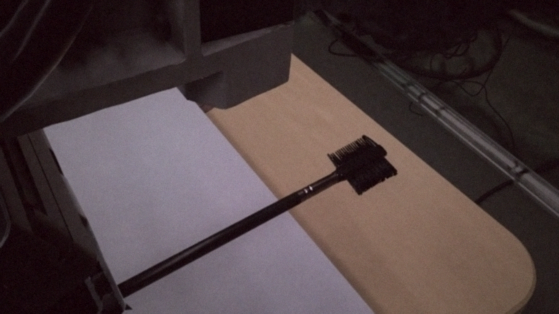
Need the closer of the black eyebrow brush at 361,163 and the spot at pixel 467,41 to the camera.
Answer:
black eyebrow brush at 361,163
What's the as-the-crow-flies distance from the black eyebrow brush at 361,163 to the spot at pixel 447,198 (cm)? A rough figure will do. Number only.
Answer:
9
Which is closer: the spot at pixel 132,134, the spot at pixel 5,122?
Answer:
spot at pixel 5,122
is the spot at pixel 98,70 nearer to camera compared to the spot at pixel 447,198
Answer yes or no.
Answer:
Yes
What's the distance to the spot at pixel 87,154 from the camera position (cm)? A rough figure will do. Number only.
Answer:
31
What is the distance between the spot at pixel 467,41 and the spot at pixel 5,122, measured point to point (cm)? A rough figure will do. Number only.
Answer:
174
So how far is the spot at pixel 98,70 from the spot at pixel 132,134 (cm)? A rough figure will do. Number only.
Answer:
21
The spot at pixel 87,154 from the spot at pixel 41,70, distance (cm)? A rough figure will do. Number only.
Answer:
24
